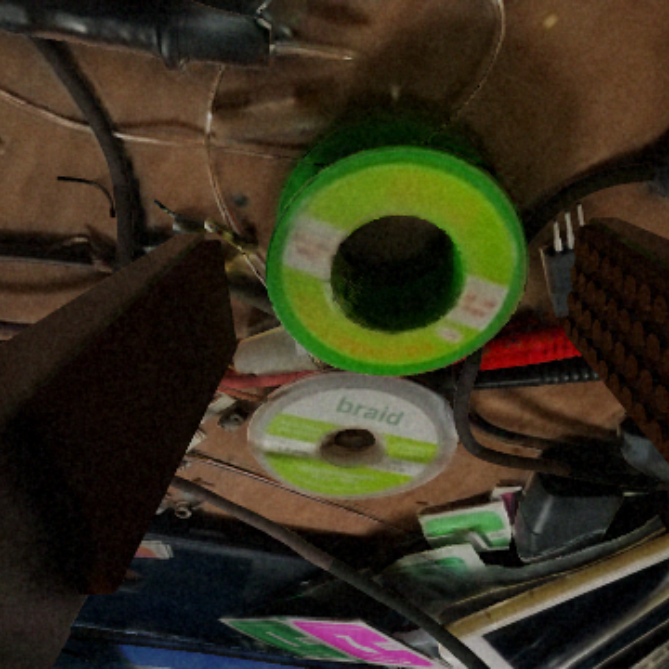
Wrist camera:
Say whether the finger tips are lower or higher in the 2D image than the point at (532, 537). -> higher
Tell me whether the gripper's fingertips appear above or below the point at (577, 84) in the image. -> below
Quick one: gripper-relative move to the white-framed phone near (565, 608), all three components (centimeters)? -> 5.3 cm right, then 10.9 cm down, then 2.0 cm forward
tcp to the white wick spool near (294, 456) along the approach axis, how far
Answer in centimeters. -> 2.6 cm
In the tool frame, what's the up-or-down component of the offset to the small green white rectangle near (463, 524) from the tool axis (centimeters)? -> 9.5 cm down
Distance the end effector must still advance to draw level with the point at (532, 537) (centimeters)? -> 2.7 cm
